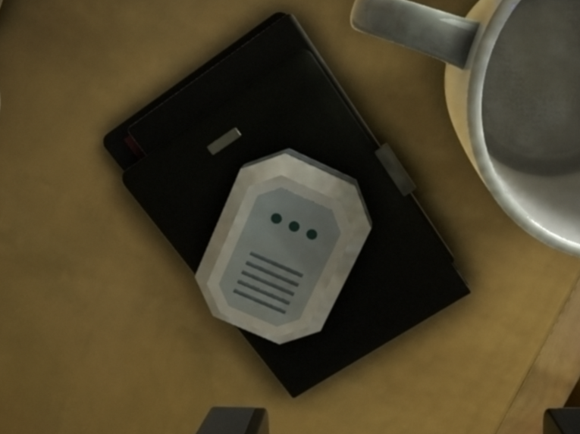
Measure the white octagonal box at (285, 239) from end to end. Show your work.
Physical span: about 6.0 cm
Opposite edges: (245, 329), (321, 163)
Apparent span = sqrt((321 - 245)^2 + (329 - 163)^2) = 183 px
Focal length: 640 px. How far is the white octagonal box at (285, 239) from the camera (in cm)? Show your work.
Distance = focal length * physical span / apparent span = 640 * 6.0 / 183 = 21.0 cm
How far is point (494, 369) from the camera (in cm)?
25.4
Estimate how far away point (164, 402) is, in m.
0.259
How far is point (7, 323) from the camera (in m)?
0.250
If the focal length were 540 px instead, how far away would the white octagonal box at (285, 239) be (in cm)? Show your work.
Distance = focal length * physical span / apparent span = 540 * 6.0 / 183 = 17.7 cm
